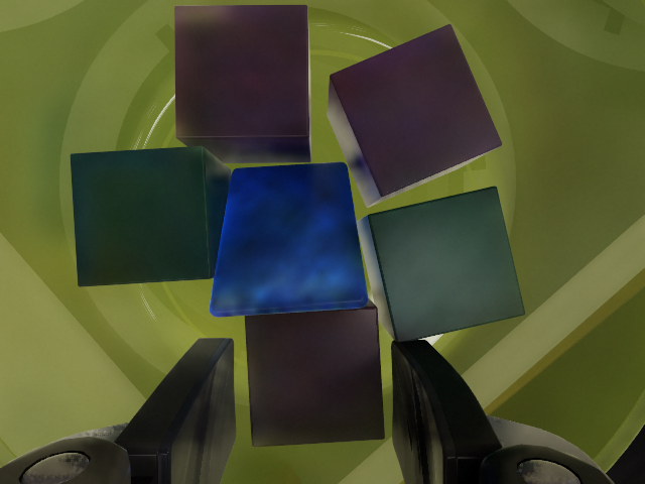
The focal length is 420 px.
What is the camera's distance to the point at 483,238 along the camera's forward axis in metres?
0.08

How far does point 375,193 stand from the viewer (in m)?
0.08

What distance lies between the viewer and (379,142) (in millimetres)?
80

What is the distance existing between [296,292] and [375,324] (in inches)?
0.66

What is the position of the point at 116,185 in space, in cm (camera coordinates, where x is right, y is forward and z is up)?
(-3.9, 7.9, 1.1)

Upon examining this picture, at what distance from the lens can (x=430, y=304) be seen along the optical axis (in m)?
0.08

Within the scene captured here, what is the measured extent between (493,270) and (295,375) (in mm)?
42

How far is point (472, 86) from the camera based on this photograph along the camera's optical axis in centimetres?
8.0

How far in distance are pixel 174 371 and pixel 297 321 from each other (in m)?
0.02

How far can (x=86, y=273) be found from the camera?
7.9 centimetres

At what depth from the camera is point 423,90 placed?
0.08m

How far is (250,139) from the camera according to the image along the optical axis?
81mm

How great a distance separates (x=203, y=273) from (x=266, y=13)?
0.05 metres

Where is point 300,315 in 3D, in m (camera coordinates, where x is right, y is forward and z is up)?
(-0.004, 0.079, -0.014)
